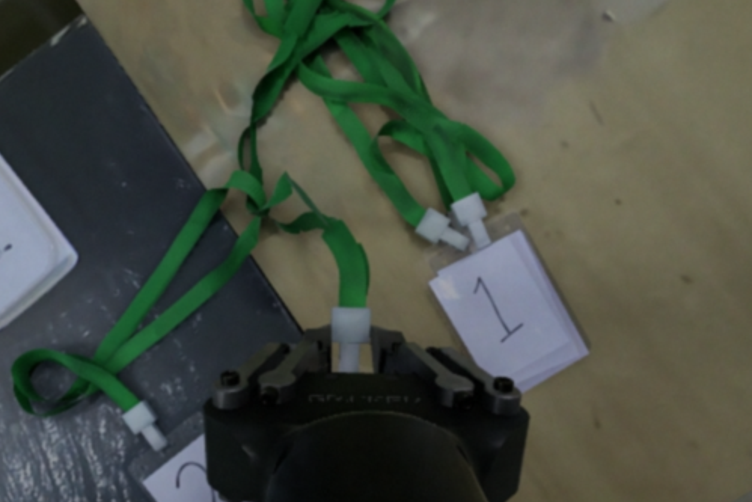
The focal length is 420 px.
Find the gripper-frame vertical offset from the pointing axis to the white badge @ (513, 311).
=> Down by 1.3 centimetres.
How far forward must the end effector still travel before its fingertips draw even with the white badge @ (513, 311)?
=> 8.1 centimetres.
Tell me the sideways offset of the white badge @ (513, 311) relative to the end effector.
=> Right by 12.5 centimetres.
